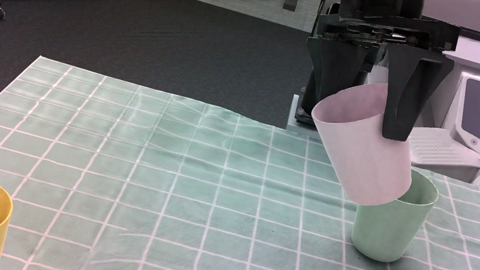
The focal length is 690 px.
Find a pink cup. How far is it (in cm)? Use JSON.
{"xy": [365, 154], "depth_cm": 54.1}
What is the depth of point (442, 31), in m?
0.494
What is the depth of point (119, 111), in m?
0.859
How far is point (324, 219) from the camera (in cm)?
75.9
